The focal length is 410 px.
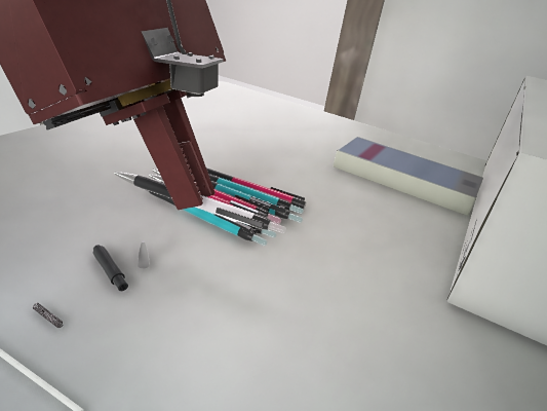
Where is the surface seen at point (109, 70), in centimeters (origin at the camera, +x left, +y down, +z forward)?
(9.0, -7.4, 22.3)

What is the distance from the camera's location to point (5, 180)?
36.9 centimetres

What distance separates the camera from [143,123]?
0.277m

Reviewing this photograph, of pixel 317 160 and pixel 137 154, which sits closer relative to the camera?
pixel 137 154

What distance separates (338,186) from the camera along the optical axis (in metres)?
0.456

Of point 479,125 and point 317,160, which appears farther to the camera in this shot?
point 479,125

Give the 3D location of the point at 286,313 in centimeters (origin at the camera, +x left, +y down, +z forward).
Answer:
(-0.9, 7.4, 27.9)

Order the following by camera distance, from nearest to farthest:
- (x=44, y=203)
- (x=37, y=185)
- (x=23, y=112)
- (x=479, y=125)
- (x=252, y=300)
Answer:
(x=252, y=300)
(x=44, y=203)
(x=37, y=185)
(x=479, y=125)
(x=23, y=112)

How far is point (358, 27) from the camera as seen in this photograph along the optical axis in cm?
72.5

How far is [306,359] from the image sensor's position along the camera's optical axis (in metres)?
0.249

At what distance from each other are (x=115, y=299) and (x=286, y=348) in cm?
11.6

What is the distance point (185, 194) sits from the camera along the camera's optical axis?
295 millimetres

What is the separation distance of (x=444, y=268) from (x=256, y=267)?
0.162 meters

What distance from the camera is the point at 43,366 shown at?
0.218 meters

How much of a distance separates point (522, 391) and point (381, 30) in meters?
0.629

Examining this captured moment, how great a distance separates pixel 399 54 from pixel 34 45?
0.649 metres

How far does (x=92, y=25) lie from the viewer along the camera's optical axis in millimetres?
217
